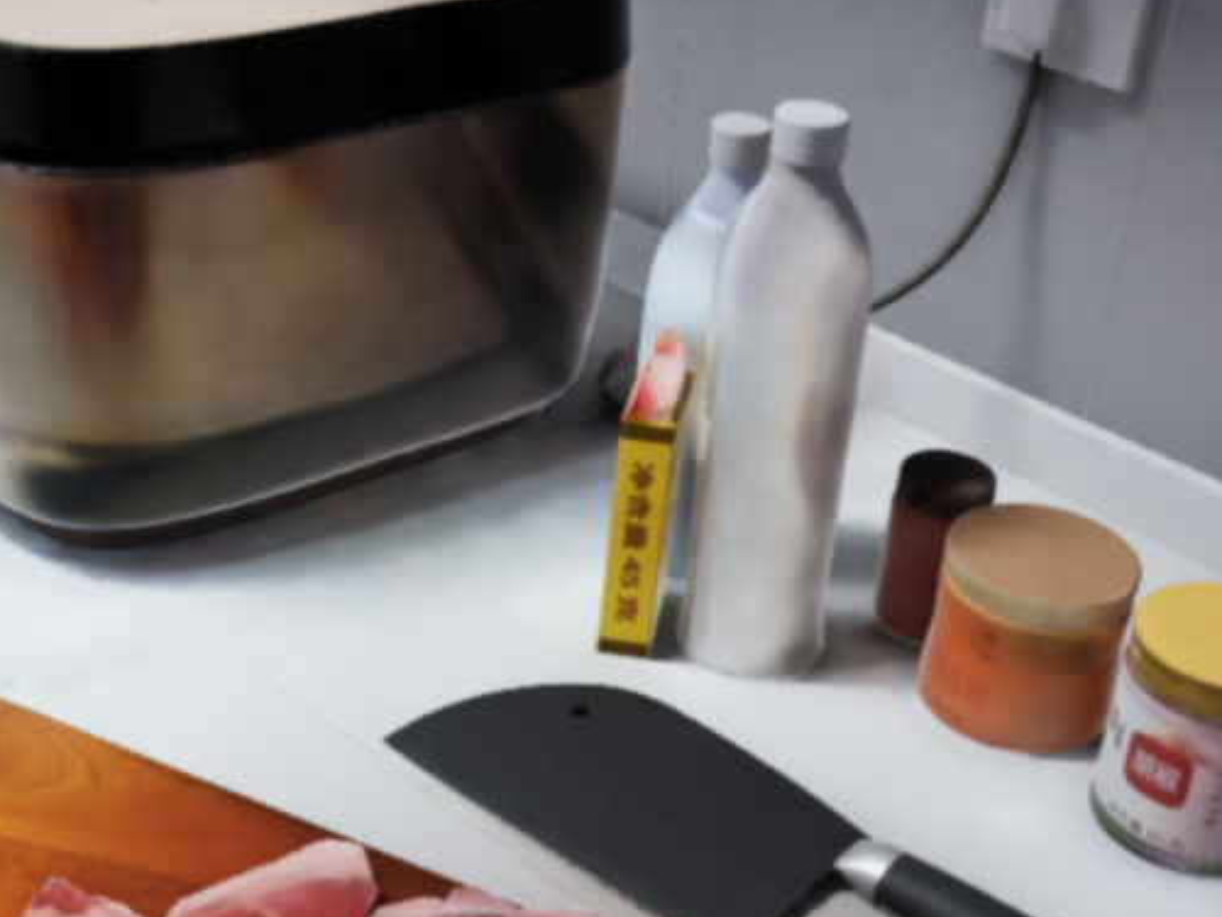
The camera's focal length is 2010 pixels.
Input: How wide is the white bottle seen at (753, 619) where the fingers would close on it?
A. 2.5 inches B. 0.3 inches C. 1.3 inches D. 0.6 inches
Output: A
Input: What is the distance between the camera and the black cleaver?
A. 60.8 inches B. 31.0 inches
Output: B
